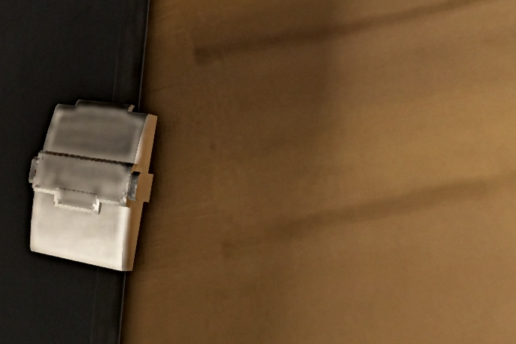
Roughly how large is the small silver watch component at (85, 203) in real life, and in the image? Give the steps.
Physical size ≈ 3.0 cm
Opposite edges: (74, 260), (106, 102)
Apparent size = sqrt((106 - 74)^2 + (260 - 102)^2) = 161 px
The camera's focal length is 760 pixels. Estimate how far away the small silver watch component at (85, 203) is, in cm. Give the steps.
Distance = focal length * physical size / apparent size = 760 * 3.0 / 161 = 14.2 cm
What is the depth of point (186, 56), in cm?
14.9
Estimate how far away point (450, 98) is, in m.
0.125
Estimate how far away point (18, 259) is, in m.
0.154
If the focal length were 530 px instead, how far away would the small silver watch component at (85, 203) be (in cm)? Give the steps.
Distance = focal length * physical size / apparent size = 530 * 3.0 / 161 = 9.9 cm
